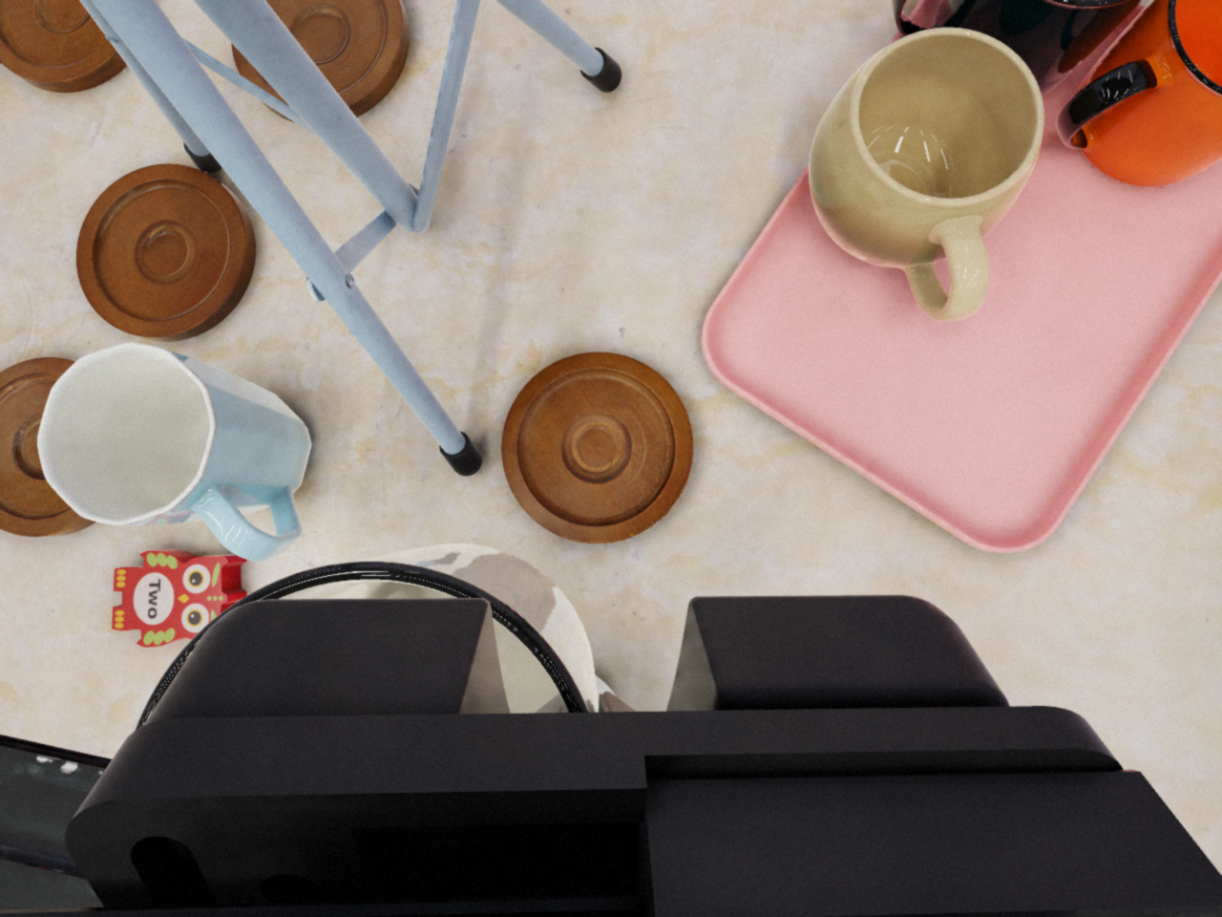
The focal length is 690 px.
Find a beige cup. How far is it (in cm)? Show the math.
Pixel: (879, 191)
Edge pixels: (819, 124), (1017, 198)
Size in the image = √((1017 − 819)² + (198 − 124)²) = 211 px
Actual size ≈ 9.8 cm
Depth = focal length × actual size ÷ size in the image = 690 × 9.8 ÷ 211 = 32.0 cm
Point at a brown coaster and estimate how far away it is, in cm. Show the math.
Pixel: (597, 412)
Edge pixels: (597, 351), (597, 543)
Size in the image = 543 − 351 = 192 px
Actual size ≈ 11.0 cm
Depth = focal length × actual size ÷ size in the image = 690 × 11.0 ÷ 192 = 39.5 cm
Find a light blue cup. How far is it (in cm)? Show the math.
Pixel: (211, 443)
Edge pixels: (159, 524), (200, 361)
Size in the image = √((200 − 159)² + (524 − 361)²) = 168 px
Actual size ≈ 7.8 cm
Depth = focal length × actual size ÷ size in the image = 690 × 7.8 ÷ 168 = 32.0 cm
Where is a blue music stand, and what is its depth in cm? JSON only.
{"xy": [238, 154], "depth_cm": 21.3}
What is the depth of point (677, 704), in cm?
5.8
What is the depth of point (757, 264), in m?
0.401
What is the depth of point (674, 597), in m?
0.396
